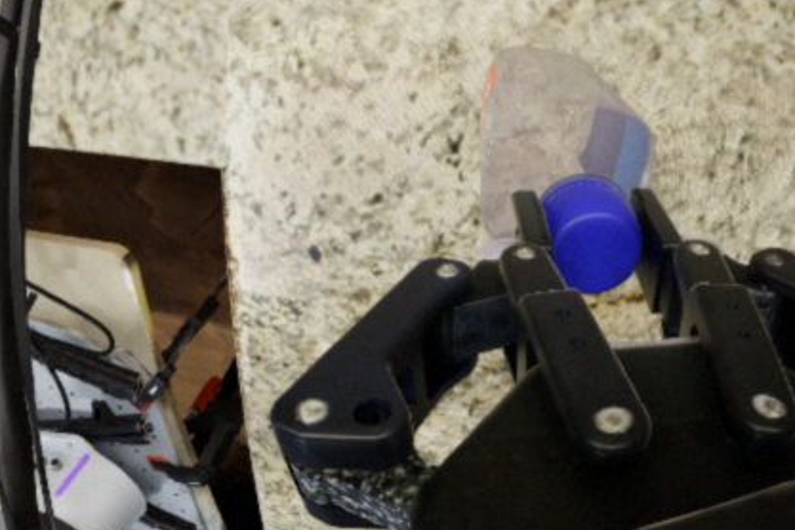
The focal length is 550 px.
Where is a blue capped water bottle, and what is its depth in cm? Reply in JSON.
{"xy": [540, 105], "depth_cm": 17.9}
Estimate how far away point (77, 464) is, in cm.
51.3
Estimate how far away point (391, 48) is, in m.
0.314
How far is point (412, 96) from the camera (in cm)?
32.8
